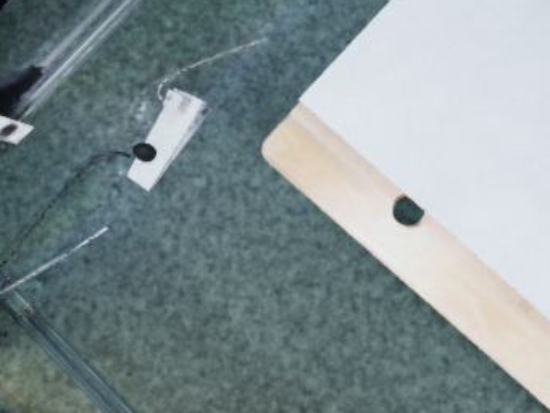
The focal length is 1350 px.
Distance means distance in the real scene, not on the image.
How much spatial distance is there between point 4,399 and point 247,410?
0.49 meters

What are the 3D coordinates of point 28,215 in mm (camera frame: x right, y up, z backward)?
(-503, -18, -2803)

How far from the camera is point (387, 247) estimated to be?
2.04 m

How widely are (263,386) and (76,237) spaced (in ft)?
1.63

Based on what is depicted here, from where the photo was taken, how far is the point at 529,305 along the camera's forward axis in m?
1.98

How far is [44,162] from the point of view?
282.2 centimetres

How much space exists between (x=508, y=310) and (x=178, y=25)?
1.14 m

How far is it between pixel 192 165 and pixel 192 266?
0.21 m

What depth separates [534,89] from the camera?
80.02 inches

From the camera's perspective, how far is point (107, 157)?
9.174ft

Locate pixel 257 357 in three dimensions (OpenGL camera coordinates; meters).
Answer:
(-0.034, -0.293, -2.639)

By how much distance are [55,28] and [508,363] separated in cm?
136.3

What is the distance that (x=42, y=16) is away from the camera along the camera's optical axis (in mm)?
2898

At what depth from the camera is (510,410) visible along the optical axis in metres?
2.52

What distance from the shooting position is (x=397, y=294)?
8.561ft

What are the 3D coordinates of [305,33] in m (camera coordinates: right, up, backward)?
(0.063, 0.355, -2.769)

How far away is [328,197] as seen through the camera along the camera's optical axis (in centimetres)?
208.0

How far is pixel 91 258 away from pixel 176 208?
199mm
